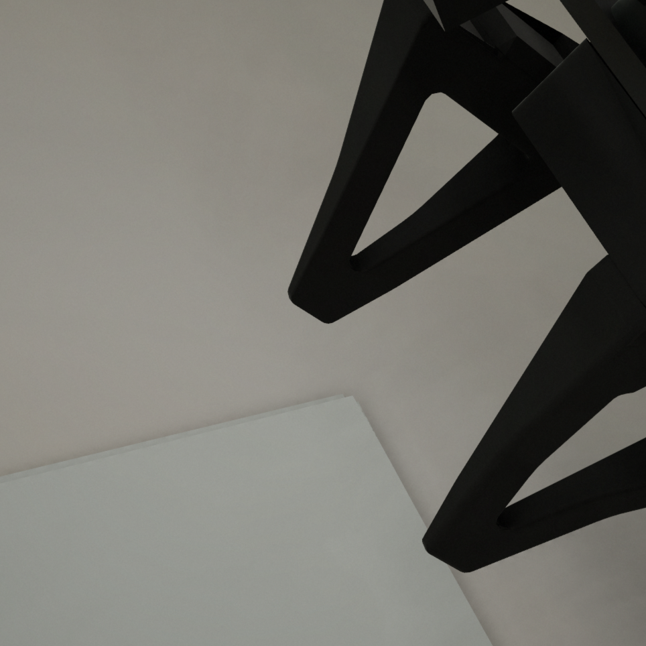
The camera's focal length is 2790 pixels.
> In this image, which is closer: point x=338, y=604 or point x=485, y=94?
point x=485, y=94
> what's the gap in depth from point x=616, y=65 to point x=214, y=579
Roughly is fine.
~0.21m
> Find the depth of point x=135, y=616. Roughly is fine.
~0.75m
